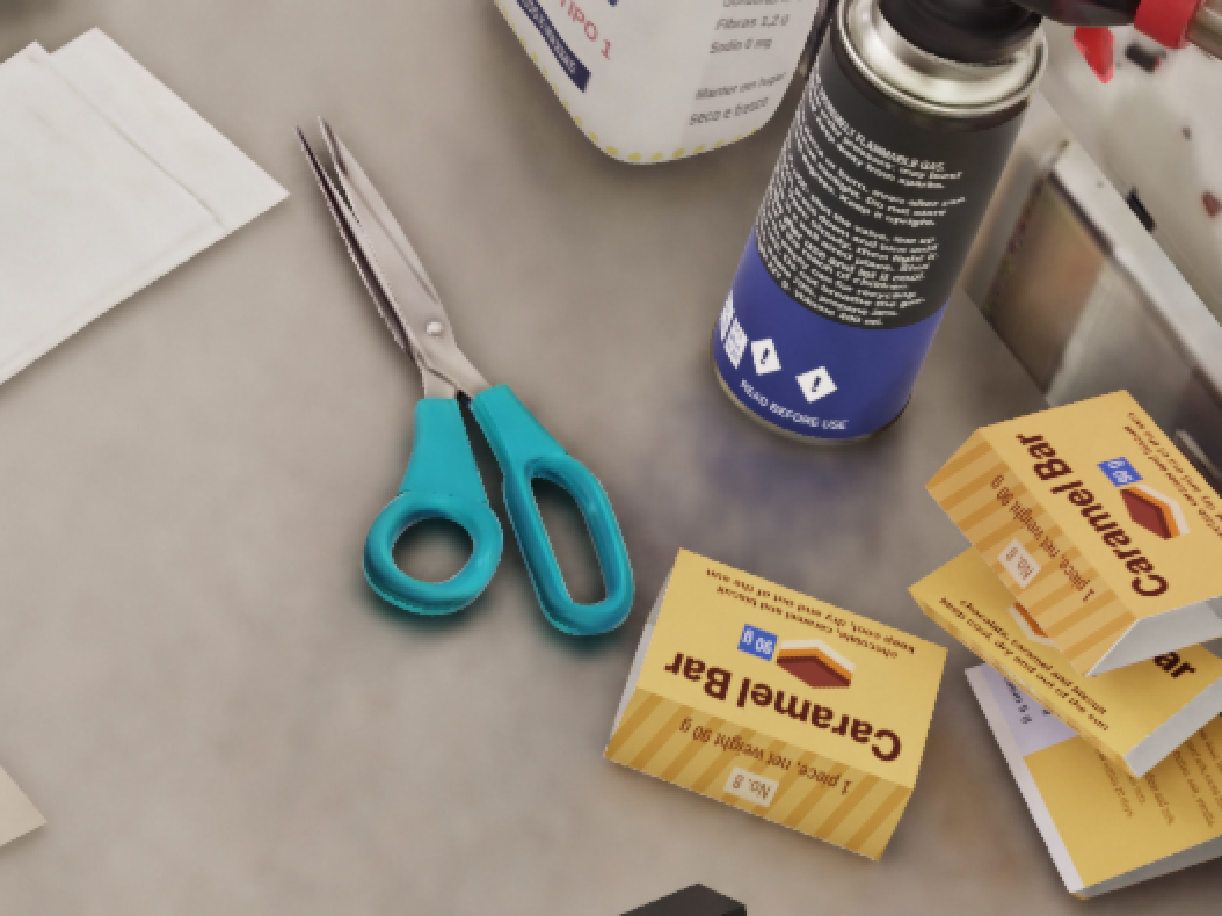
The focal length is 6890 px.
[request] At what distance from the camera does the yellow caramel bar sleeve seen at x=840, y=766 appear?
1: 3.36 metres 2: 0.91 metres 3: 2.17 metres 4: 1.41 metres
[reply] 3
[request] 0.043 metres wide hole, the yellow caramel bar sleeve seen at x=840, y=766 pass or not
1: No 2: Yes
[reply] 1
